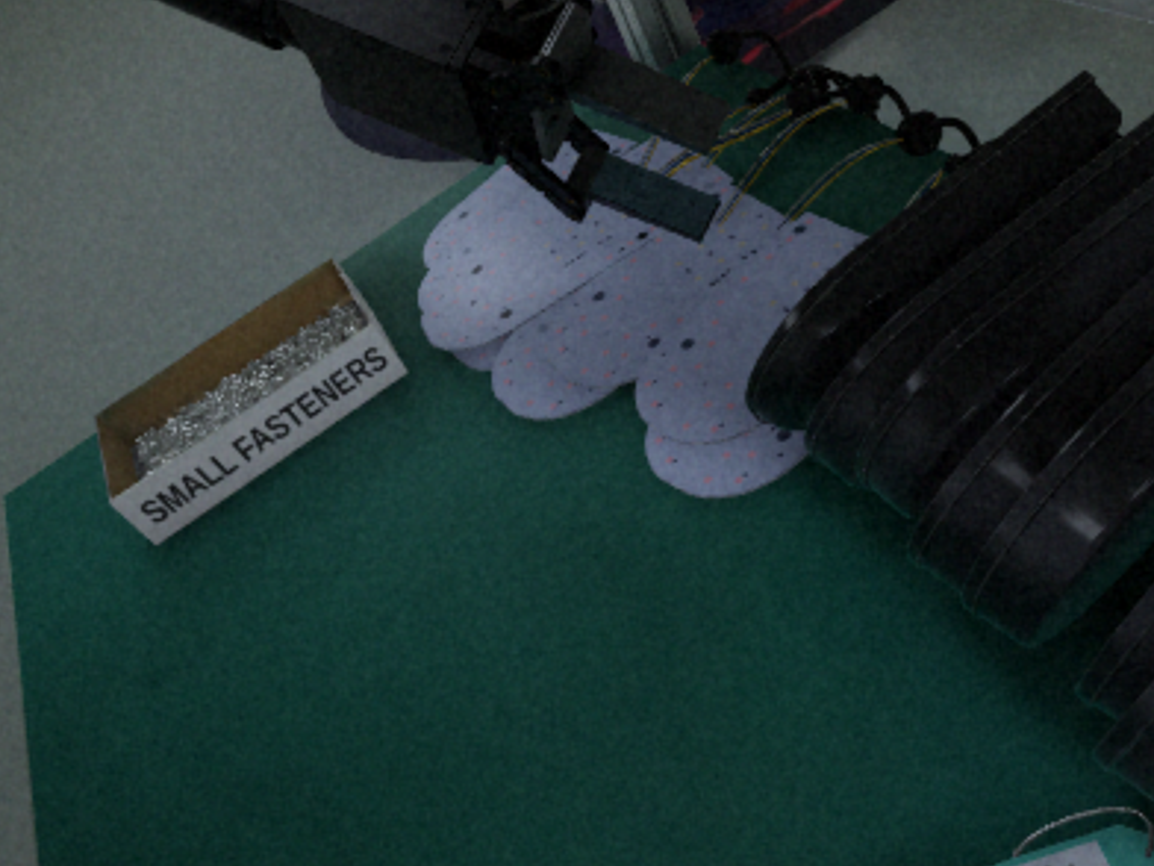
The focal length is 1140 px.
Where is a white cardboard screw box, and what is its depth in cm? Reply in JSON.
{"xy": [242, 460], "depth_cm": 67.2}
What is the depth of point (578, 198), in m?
0.566
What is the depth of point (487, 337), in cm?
67.2
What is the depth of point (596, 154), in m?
0.568
